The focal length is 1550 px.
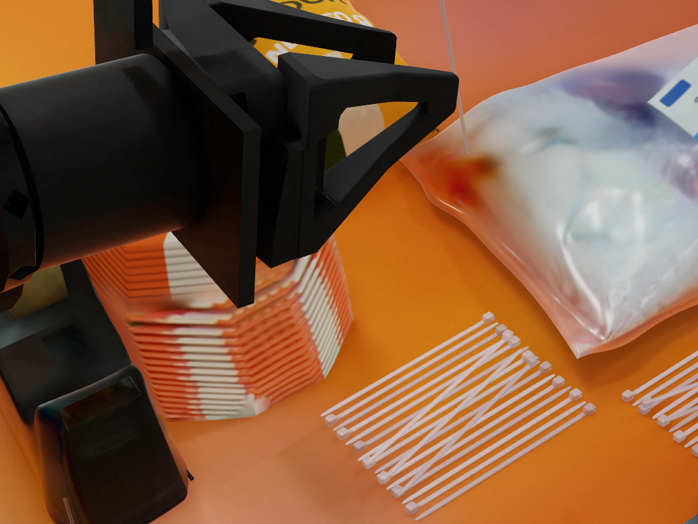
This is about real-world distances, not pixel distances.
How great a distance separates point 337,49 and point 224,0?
0.165 feet

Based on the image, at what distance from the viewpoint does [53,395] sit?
0.65 m

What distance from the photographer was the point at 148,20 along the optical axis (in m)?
0.45

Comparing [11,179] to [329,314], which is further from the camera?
[329,314]

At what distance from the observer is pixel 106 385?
2.064 ft

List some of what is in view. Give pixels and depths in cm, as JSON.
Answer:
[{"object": "white zip tie", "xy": [460, 374], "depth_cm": 70.3}]

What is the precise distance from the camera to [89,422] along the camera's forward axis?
24.47 inches

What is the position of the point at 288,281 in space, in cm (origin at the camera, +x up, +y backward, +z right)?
(-0.8, -67.9, -2.7)

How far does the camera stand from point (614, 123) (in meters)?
0.77

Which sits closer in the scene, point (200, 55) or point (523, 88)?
point (200, 55)

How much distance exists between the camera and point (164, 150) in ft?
1.53

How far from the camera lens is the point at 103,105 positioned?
46.1cm

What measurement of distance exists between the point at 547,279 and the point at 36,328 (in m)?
0.23

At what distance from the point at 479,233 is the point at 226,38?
295 millimetres

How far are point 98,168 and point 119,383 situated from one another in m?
0.19

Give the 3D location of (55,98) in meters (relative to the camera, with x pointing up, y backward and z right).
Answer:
(0.048, -0.459, -0.087)

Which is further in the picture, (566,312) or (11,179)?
(566,312)

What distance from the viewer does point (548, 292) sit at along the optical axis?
0.72m
